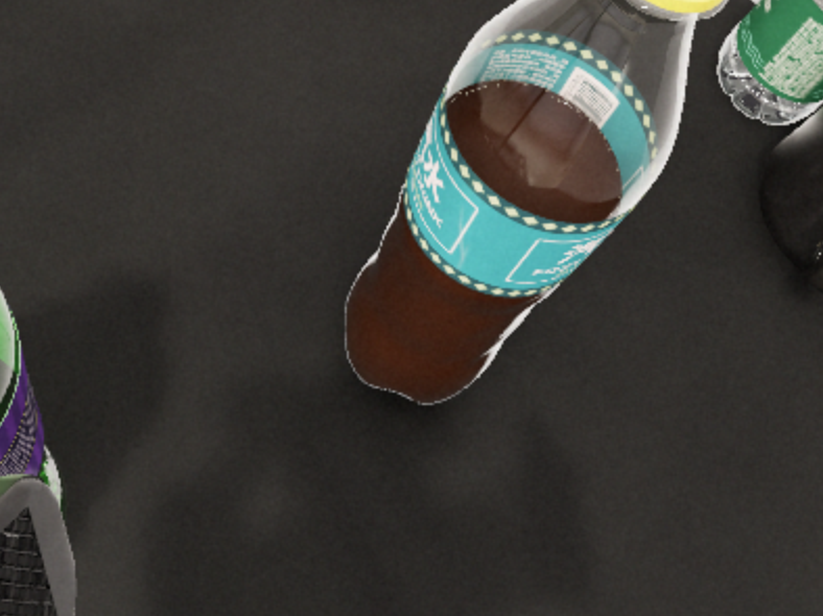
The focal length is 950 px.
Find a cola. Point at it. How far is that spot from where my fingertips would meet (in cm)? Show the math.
Where the fingertips would meet: at (477, 508), depth ≈ 12.0 cm
Cola: at (533, 103), depth ≈ 22.4 cm
Ahead = object depth − fingertip depth = 22.4 − 12.0 = 10.4 cm
Right of the fingertips ≈ 1.5 cm
Down from the fingertips ≈ -7.3 cm
Distance = √(ahead² + right² + down²) = √(10.4² + 1.5² + (-7.3)²) = 12.8 cm
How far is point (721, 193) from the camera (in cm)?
48.9
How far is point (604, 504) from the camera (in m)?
0.397
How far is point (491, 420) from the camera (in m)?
0.397
